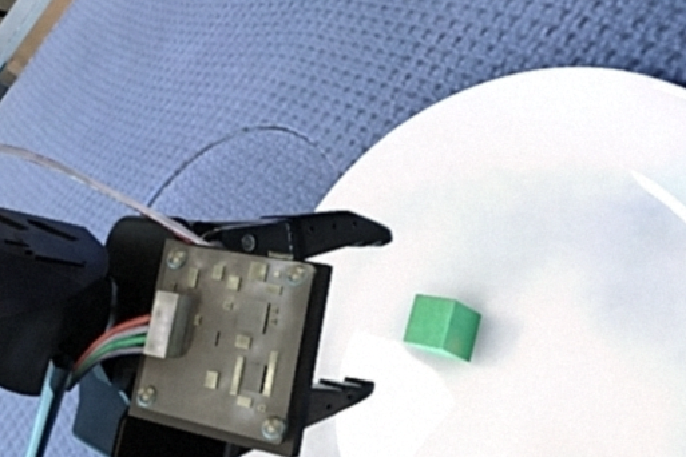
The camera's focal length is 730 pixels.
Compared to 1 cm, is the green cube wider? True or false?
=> True.
